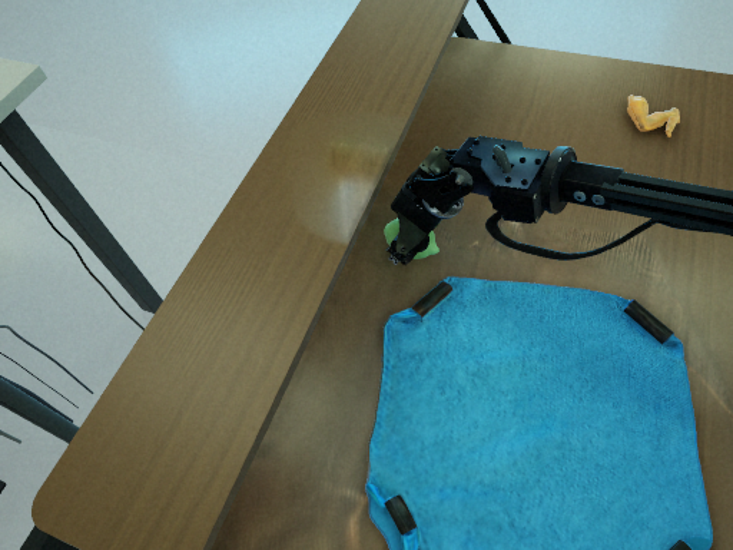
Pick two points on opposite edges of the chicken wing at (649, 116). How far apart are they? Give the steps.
Physical span ≈ 6.1 cm
Opposite edges: (627, 109), (675, 125)
Apparent span = √((675 - 627)² + (125 - 109)²) = 51 px
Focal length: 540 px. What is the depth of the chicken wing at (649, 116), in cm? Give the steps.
Distance from the camera = focal length × physical span / apparent span = 540 × 6.1 / 51 = 64.6 cm
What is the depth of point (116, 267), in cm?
128.4
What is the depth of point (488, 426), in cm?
50.3
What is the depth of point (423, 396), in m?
0.524
